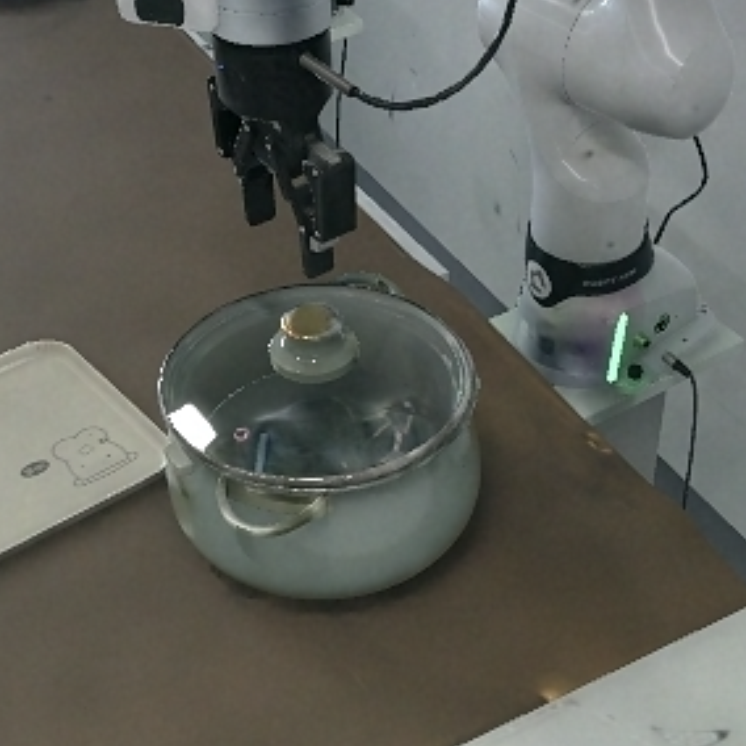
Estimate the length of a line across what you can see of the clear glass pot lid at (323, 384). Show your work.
True size ~ 23.5 cm
Opposite edges: (157, 384), (470, 384)
Size in the image = 470 - 157 = 313 px
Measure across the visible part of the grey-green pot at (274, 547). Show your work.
True size ~ 23.4 cm
Opposite edges: (186, 535), (480, 451)
Size in the image = sqrt((480 - 186)**2 + (535 - 451)**2) = 306 px
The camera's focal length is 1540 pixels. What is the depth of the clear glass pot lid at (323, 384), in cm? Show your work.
Distance from the camera = focal length * true size / size in the image = 1540 * 23.5 / 313 = 115.6 cm
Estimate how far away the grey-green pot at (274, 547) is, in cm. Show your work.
Distance from the camera = focal length * true size / size in the image = 1540 * 23.4 / 306 = 117.8 cm
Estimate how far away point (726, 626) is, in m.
1.198
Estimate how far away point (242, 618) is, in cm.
119.2
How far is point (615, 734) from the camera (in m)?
1.127
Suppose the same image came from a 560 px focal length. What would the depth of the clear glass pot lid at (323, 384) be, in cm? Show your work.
Distance from the camera = focal length * true size / size in the image = 560 * 23.5 / 313 = 42.0 cm
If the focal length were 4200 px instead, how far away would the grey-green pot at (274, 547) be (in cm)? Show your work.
Distance from the camera = focal length * true size / size in the image = 4200 * 23.4 / 306 = 321.2 cm
